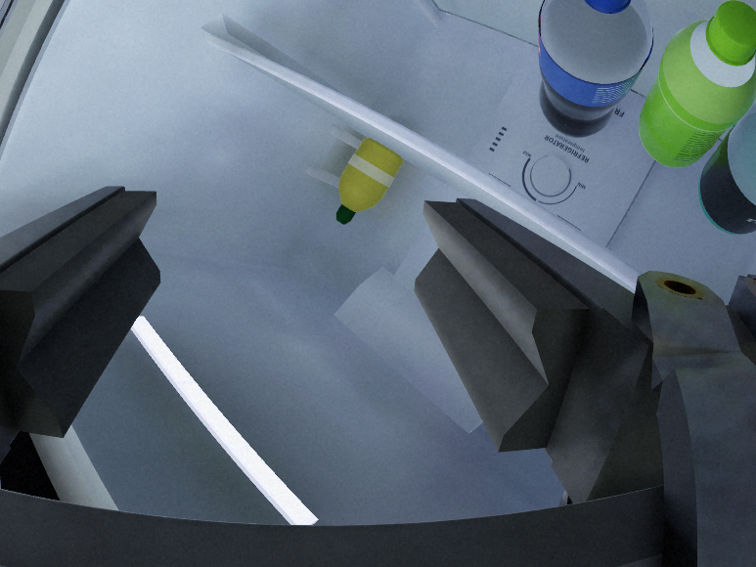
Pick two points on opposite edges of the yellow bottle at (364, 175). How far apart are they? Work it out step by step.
Physical size: about 5.3 cm
Edge pixels: (347, 166), (387, 189)
Size in the image = sqrt((387 - 347)^2 + (189 - 166)^2) = 46 px
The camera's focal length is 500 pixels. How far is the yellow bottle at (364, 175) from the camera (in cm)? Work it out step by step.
Depth = focal length * physical size / size in the image = 500 * 5.3 / 46 = 57.6 cm
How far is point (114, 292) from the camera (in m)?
0.086
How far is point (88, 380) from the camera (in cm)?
6.7
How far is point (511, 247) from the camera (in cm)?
7.5
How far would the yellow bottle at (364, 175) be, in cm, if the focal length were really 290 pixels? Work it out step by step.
Depth = focal length * physical size / size in the image = 290 * 5.3 / 46 = 33.4 cm
